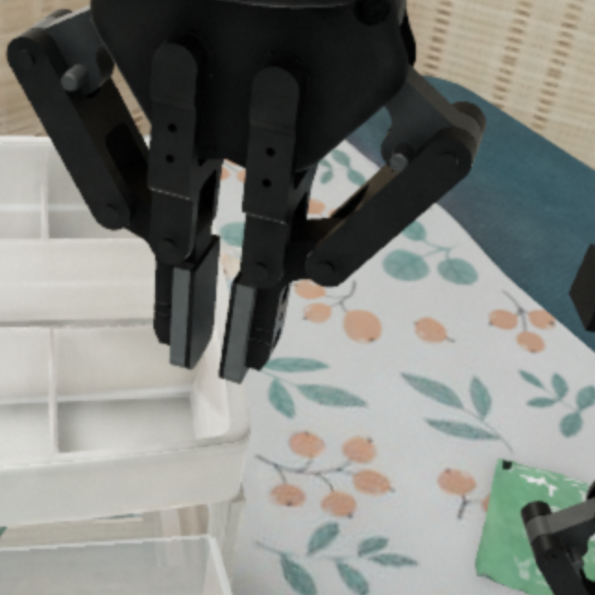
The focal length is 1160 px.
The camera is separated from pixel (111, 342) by 396 mm.
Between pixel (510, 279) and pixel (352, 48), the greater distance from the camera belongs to pixel (510, 279).
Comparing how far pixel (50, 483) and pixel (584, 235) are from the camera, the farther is pixel (584, 235).
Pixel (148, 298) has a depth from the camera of 445 mm.
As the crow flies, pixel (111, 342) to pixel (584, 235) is 584 mm.
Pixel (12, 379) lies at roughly 397 mm from the camera.
